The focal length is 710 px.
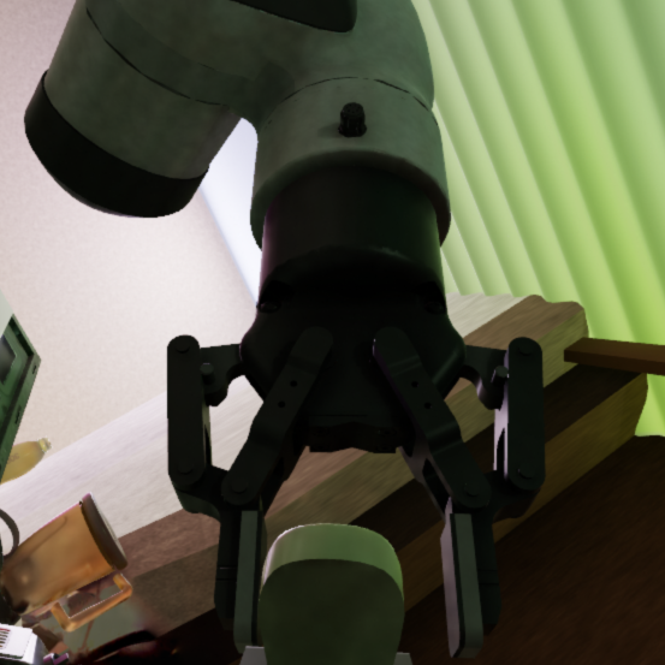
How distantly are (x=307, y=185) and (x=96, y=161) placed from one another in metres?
0.13

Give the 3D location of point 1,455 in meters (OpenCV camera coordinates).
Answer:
(-0.307, 0.113, 0.654)

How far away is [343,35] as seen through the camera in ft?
1.02

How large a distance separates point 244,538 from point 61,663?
0.73 meters

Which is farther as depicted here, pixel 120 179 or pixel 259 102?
pixel 120 179

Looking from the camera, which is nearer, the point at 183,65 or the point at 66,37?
the point at 183,65

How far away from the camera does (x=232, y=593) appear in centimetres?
21.4

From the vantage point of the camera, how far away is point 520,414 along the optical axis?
9.64 inches

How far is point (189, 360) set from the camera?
0.26 m

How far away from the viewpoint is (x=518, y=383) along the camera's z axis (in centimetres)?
25.2

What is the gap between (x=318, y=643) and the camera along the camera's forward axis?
0.12m

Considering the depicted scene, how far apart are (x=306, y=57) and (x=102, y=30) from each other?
8.9 centimetres

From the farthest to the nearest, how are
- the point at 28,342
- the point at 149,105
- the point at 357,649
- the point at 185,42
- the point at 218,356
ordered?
the point at 28,342
the point at 149,105
the point at 185,42
the point at 218,356
the point at 357,649

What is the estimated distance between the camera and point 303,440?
0.26 metres

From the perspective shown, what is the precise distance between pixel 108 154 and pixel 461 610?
257 mm

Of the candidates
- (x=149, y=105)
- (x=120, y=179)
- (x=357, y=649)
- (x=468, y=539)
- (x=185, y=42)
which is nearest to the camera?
(x=357, y=649)

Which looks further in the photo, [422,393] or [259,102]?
[259,102]

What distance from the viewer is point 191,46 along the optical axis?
29.4 centimetres

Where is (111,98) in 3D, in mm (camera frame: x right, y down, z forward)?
(-101, -107, 319)

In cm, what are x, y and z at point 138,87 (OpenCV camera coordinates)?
(-8.6, -11.0, 31.1)

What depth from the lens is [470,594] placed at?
211 mm

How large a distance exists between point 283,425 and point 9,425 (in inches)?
21.99

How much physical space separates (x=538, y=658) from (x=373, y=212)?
6.233 ft
